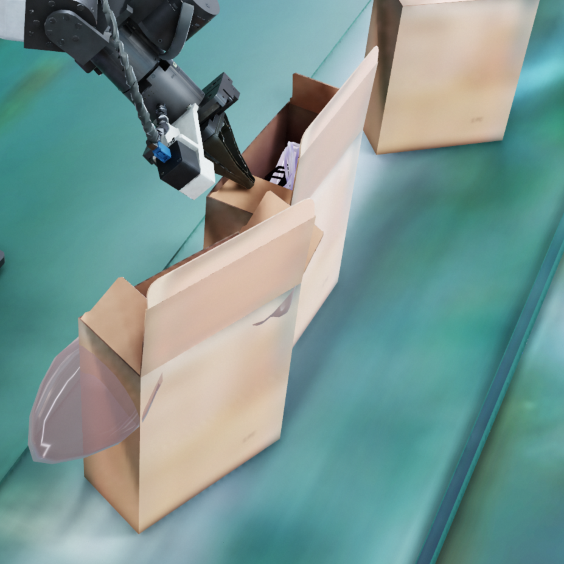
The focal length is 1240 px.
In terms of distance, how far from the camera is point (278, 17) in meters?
1.887

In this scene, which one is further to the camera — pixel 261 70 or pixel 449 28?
pixel 261 70

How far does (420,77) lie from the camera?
159.7 cm

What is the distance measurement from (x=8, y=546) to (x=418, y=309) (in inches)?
21.74

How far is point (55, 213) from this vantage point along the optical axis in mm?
1526

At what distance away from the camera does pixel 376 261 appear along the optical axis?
1.522m

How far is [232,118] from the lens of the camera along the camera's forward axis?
1.694m

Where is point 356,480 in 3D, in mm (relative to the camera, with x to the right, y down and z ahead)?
(77, 206, 1281)

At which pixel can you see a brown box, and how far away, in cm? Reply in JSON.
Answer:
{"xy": [149, 472], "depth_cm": 115.5}

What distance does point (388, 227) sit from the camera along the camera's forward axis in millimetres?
1569

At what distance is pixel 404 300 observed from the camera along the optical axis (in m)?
1.477

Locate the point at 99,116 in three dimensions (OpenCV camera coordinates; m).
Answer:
(-0.247, -0.224, 1.672)

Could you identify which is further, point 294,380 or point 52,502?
point 294,380

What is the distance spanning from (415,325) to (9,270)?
480 mm

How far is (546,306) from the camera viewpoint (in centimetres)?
148.4

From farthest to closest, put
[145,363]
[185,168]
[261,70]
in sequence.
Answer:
[261,70], [185,168], [145,363]

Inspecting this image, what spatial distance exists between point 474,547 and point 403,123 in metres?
0.633

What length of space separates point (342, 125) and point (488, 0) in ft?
1.345

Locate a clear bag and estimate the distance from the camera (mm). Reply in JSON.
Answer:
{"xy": [81, 396], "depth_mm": 1104}
